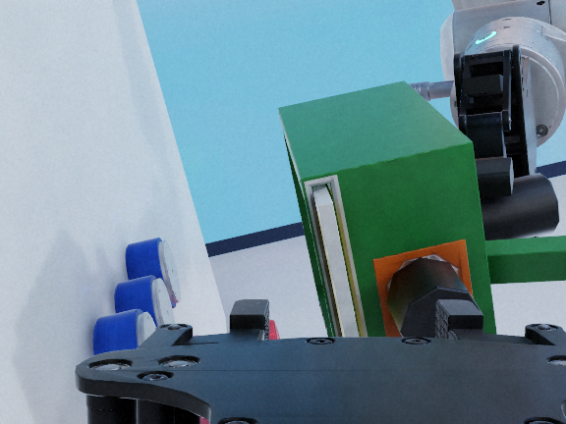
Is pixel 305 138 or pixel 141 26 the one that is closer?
pixel 305 138

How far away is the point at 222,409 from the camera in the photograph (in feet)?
0.346

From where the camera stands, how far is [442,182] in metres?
0.236

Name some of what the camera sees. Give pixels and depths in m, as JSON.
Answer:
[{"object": "flat panel", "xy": [341, 300], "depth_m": 0.233}]

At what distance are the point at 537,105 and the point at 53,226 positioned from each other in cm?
23.7

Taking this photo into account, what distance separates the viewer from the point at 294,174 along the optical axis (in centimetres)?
32.3

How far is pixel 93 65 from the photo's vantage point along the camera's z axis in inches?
21.24

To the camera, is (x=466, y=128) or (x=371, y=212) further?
(x=466, y=128)

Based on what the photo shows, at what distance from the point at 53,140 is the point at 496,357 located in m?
0.303

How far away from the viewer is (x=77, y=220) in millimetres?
402

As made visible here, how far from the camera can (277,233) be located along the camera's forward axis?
3.860 ft

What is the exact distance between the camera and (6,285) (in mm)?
284

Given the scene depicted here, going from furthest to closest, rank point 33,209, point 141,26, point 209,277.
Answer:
point 209,277 → point 141,26 → point 33,209

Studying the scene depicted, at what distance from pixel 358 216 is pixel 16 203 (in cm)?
14.4

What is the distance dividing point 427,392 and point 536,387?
0.015 metres

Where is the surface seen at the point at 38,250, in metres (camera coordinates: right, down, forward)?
(-0.096, 0.015, 0.330)

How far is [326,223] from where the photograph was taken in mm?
224

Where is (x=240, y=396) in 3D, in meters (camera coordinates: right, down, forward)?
(-0.006, 0.025, 0.111)
